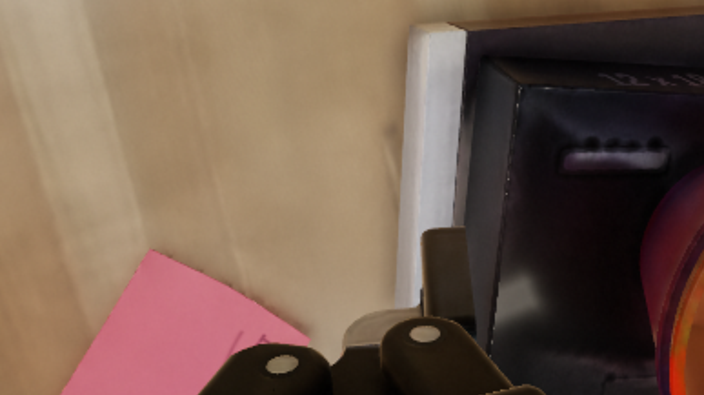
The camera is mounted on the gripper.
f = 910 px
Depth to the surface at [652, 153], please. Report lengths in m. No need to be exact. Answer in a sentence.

The z-distance from the camera to the surface at [652, 153] is 0.30 metres.

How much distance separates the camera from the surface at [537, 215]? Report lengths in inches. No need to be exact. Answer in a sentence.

In this image, the depth of the surface at [537, 215] is roughly 12 inches.

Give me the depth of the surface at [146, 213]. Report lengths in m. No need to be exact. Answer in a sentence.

The estimated depth of the surface at [146, 213] from the camera is 0.31 metres.

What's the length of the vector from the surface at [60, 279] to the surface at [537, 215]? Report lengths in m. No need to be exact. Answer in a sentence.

The distance separating the surface at [60, 279] and the surface at [537, 215] is roughly 0.16 metres.

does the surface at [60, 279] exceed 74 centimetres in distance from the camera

No.

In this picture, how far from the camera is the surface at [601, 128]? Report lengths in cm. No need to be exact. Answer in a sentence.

The surface at [601, 128] appears at a camera distance of 29 centimetres.

